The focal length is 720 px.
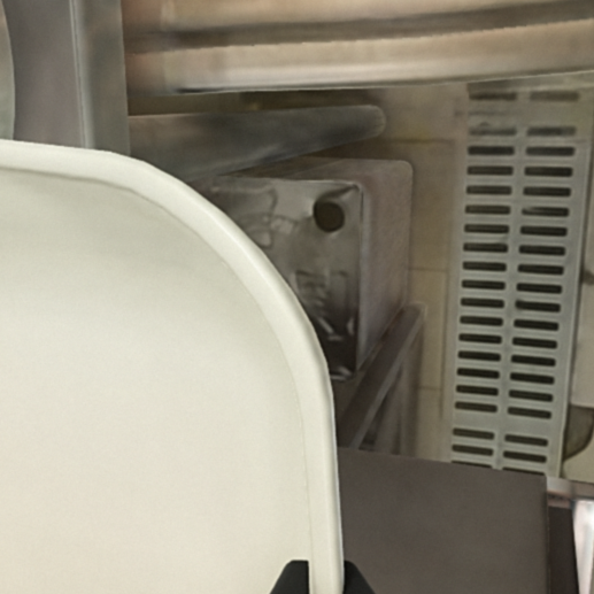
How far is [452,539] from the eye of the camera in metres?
0.529

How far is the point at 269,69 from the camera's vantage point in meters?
0.484

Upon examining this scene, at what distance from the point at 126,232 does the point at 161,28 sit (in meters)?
0.412

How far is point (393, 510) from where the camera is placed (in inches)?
22.30

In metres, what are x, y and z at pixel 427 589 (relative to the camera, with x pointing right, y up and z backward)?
(0.086, -0.192, -0.476)

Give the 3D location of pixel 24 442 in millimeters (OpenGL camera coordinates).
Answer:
(-66, -35, -175)

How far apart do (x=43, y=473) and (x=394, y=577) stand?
1.210 ft

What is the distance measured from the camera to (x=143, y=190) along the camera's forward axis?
0.293ft

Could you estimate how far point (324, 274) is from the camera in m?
0.832

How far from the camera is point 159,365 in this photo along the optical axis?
15.4 cm

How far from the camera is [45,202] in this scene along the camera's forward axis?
12.5 centimetres

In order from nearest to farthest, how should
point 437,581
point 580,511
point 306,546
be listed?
point 306,546
point 437,581
point 580,511

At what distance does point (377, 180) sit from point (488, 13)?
1.448ft

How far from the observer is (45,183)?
0.106 meters

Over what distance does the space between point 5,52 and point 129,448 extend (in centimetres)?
17.2

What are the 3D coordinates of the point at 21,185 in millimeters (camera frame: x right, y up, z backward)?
(-43, 18, -113)

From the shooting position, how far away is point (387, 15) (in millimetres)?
453

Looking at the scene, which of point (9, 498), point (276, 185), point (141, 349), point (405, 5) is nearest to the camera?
point (141, 349)

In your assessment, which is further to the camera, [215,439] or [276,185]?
[276,185]

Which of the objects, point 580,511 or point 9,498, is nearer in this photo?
point 9,498

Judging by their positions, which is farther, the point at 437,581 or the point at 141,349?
the point at 437,581

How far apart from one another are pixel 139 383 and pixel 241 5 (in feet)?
1.258

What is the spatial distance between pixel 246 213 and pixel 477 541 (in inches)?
18.20
